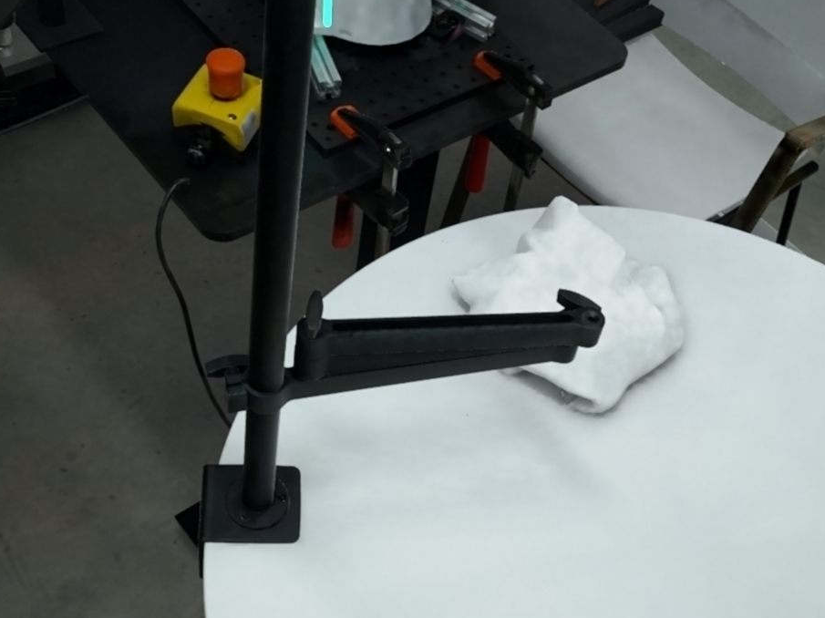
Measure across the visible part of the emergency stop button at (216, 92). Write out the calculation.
Actual size ≈ 11.1 cm
Opposite edges: (215, 156), (218, 49)
Apparent size = sqrt((218 - 215)^2 + (156 - 49)^2) = 107 px
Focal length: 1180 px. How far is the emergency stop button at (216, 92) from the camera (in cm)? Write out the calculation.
Depth = focal length * actual size / apparent size = 1180 * 11.1 / 107 = 122.4 cm
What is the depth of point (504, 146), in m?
1.41
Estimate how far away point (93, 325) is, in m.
1.99
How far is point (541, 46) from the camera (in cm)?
142.9
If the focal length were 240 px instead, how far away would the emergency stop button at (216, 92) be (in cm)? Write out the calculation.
Depth = focal length * actual size / apparent size = 240 * 11.1 / 107 = 24.9 cm
